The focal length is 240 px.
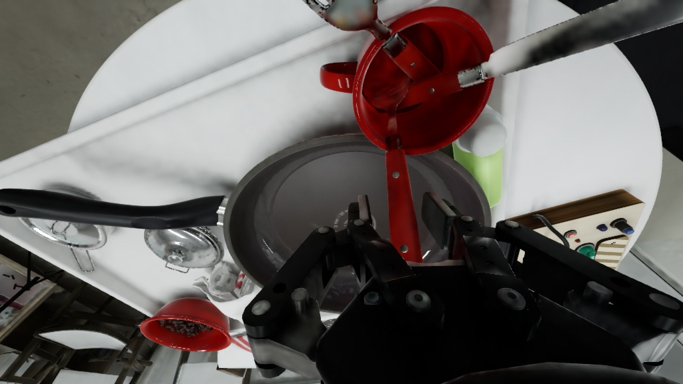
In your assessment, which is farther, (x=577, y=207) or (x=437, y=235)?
(x=577, y=207)

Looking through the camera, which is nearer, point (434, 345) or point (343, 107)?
point (434, 345)

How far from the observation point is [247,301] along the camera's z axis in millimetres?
362

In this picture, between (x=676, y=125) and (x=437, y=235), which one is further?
(x=676, y=125)

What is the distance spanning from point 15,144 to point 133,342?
1162 millimetres

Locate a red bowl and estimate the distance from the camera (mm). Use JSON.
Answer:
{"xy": [180, 341], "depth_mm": 496}

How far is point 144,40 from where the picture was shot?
20.9cm

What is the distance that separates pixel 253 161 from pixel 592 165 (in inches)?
15.92

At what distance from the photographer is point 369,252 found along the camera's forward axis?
92mm

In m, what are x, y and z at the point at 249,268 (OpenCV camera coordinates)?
(-0.125, 0.104, 0.320)

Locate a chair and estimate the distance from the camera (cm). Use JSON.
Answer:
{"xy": [112, 338], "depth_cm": 135.3}

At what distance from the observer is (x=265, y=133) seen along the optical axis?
25.6 cm

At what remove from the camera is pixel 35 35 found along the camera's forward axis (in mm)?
824

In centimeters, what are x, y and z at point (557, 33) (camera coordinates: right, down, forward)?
(10.6, -7.8, 11.6)

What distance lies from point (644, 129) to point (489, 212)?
0.640 feet

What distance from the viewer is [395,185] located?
0.16 metres

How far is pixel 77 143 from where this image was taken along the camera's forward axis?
23.7 cm

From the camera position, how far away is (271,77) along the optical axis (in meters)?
0.22

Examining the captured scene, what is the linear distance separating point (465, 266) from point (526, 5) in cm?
19.7

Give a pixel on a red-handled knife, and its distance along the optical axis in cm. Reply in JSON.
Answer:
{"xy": [590, 27], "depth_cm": 10.7}
